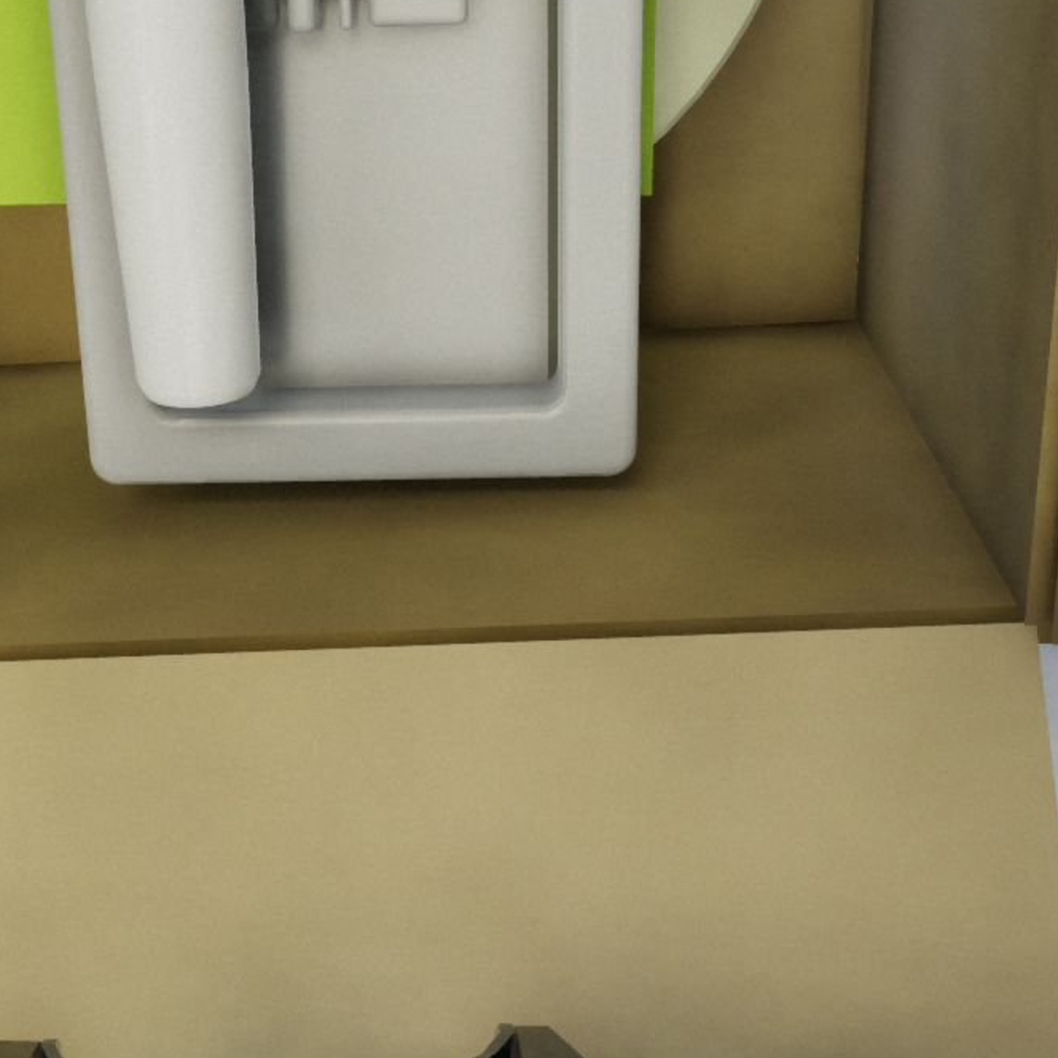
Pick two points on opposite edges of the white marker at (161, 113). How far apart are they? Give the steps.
Physical size ≈ 1.4 cm
Edges: (100, 118), (250, 107)
Apparent size = √((250 - 100)² + (118 - 107)²) = 150 px
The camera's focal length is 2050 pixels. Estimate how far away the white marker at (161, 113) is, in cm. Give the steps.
Depth = focal length × physical size / apparent size = 2050 × 1.4 / 150 = 19.1 cm
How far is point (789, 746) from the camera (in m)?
0.182
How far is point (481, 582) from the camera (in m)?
0.201
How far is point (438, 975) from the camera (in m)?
0.179
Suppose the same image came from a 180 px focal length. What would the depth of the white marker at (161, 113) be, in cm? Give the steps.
Depth = focal length × physical size / apparent size = 180 × 1.4 / 150 = 1.7 cm
